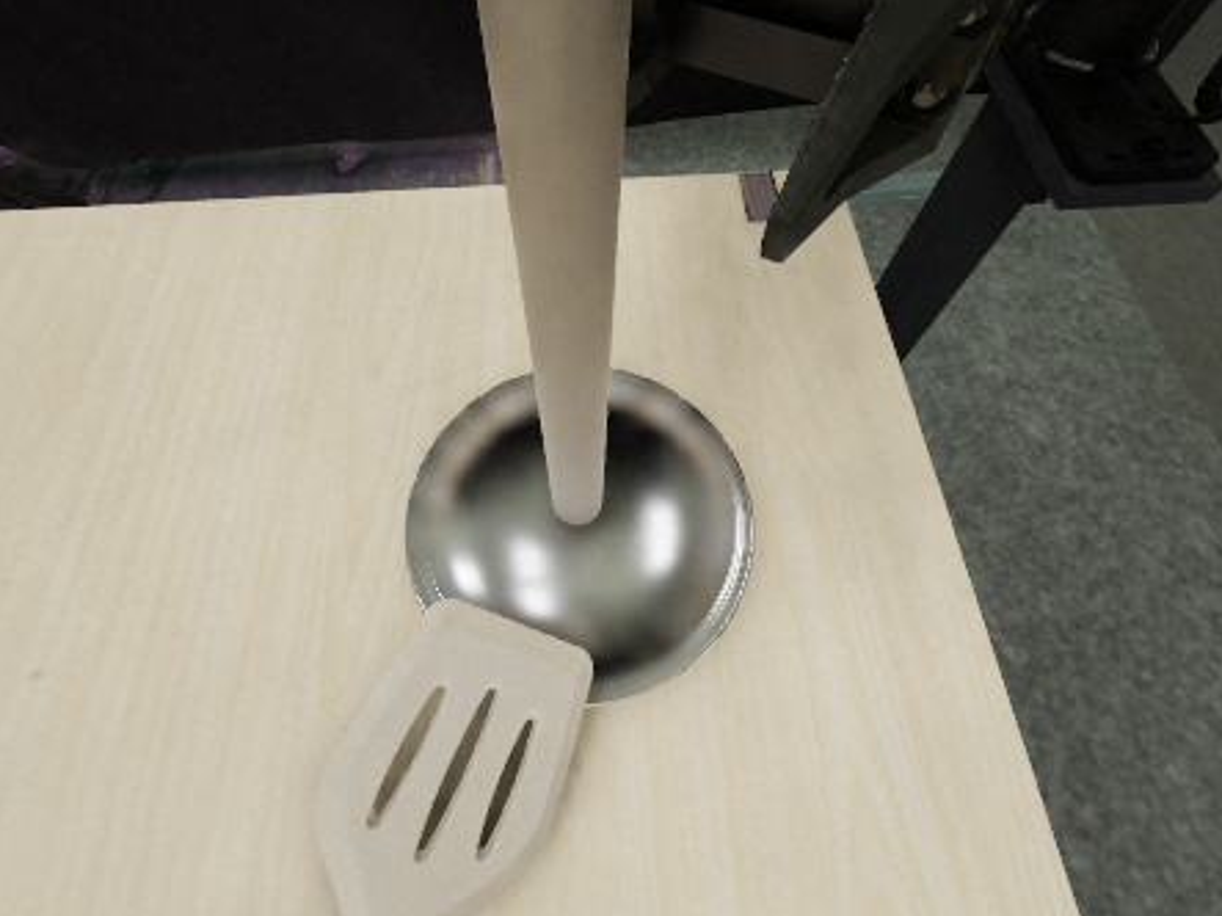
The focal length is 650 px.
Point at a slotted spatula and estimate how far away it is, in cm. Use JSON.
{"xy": [420, 881], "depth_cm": 20.9}
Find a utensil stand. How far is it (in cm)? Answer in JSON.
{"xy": [646, 564], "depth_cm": 25.7}
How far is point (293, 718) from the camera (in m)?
0.249
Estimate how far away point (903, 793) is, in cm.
23.0
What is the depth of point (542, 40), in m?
0.079
